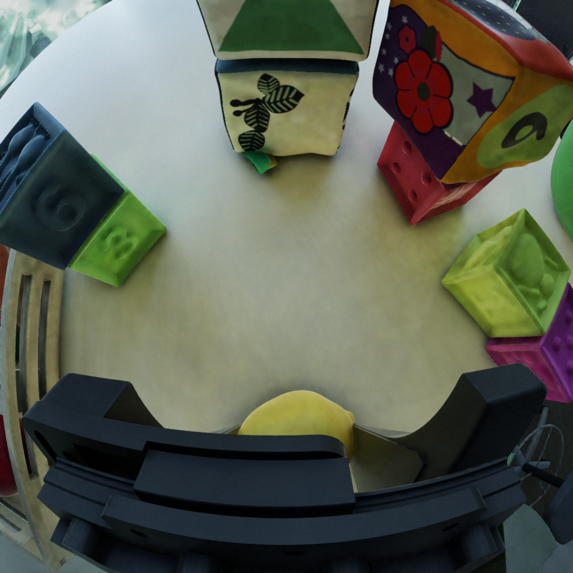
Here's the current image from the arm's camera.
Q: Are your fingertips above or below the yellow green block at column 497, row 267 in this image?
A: In the image, the fingertips are below the yellow green block at column 497, row 267.
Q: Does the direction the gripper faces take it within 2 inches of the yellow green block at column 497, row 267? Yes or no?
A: no
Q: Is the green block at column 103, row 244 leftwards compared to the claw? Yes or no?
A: yes
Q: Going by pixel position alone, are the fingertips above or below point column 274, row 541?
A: In the picture, the fingertips are above point column 274, row 541.
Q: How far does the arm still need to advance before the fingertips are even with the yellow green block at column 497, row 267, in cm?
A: Close to 0.7 centimetres.
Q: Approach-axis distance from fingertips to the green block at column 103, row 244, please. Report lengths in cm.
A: Something like 3.2 centimetres.
